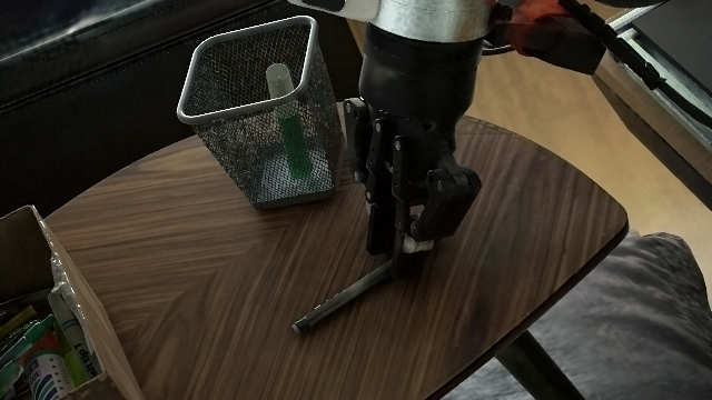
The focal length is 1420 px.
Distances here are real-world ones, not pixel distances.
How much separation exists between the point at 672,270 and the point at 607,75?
1.121 feet

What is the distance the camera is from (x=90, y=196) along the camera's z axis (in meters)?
1.156

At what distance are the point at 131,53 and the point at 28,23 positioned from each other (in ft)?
0.618

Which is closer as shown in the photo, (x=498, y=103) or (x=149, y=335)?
(x=149, y=335)

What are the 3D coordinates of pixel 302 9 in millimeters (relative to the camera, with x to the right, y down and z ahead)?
(-92, -325, 2421)

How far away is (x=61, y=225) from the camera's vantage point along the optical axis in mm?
1141

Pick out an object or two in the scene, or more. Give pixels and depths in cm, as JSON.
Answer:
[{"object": "mesh basket", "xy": [329, 155], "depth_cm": 104.1}]

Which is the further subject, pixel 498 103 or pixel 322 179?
pixel 498 103

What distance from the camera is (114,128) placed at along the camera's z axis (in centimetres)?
250.4

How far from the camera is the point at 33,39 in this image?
94.24 inches

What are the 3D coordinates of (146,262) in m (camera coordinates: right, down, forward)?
(-0.158, 0.047, 1.072)

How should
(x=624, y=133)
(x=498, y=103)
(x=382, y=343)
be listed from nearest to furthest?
(x=382, y=343), (x=624, y=133), (x=498, y=103)

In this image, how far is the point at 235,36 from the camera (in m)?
1.057

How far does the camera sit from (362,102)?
96.7 centimetres

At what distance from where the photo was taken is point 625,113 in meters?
1.399

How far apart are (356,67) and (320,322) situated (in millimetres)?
1586

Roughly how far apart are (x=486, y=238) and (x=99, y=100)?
1594 millimetres

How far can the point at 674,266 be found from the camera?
1647 millimetres
